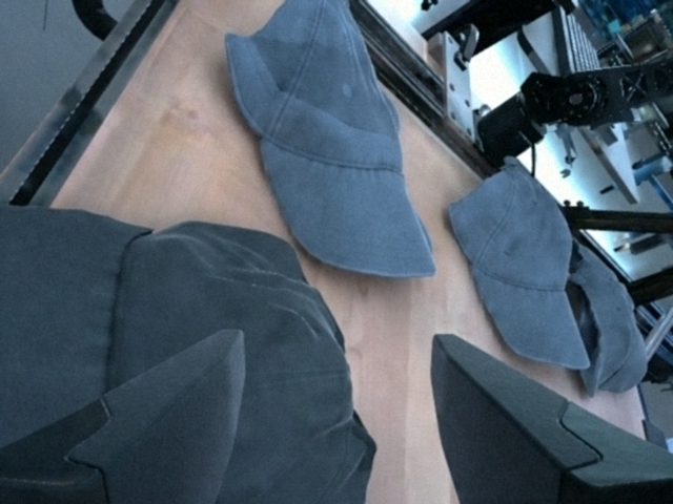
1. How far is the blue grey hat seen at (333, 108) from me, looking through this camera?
Its depth is about 35.1 cm.
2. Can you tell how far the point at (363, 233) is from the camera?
Somewhere near 35.6 cm.
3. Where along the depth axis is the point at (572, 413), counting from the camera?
Roughly 6.7 cm from the viewpoint.
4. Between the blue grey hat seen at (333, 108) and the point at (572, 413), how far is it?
Best guess: 30.8 cm.
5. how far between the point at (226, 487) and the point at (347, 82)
Approximately 27.5 cm.
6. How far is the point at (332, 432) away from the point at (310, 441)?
Estimated: 2.5 cm.
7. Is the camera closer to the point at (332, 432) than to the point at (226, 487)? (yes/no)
no
